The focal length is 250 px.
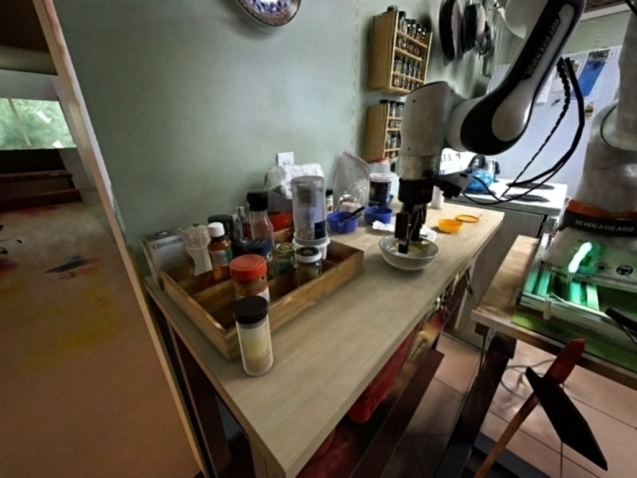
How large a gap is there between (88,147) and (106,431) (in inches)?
50.97

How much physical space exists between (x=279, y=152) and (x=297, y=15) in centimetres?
37.4

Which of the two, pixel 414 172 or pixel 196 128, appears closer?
pixel 414 172

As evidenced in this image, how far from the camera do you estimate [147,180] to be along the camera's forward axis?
1.761ft

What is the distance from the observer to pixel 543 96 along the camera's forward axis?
1673 mm

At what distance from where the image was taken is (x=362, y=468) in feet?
2.80

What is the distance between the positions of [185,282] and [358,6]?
3.472 ft

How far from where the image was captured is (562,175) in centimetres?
172.6

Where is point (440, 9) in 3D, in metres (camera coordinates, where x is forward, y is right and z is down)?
(1.079, 0.537, -1.007)

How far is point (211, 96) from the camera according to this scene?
1.927ft

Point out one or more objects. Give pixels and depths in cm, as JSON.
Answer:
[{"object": "upturned jar", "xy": [313, 220], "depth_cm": 56.1}]

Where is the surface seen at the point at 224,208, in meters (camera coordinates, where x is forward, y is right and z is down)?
(0.686, -0.263, -0.084)

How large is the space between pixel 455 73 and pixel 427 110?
1681mm

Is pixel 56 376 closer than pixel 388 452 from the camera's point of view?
No

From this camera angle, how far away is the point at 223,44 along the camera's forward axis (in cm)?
57.8

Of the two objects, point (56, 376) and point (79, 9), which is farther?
point (56, 376)

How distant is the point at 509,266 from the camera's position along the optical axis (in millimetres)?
711

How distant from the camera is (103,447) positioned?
103.5 cm
